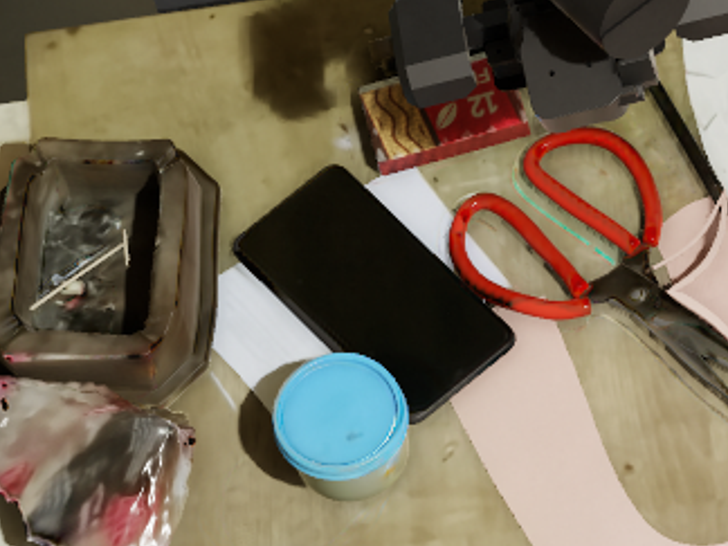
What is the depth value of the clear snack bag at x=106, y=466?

3.49 metres

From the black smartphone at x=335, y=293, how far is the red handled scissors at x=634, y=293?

0.17 metres

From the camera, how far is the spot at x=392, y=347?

3.54 metres

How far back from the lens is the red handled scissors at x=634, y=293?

3.53 metres

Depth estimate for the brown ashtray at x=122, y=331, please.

3.57 metres

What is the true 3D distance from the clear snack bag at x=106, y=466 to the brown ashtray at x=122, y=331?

0.10 metres

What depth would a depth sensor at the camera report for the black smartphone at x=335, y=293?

3.57 metres

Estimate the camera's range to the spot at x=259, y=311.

3.58 metres

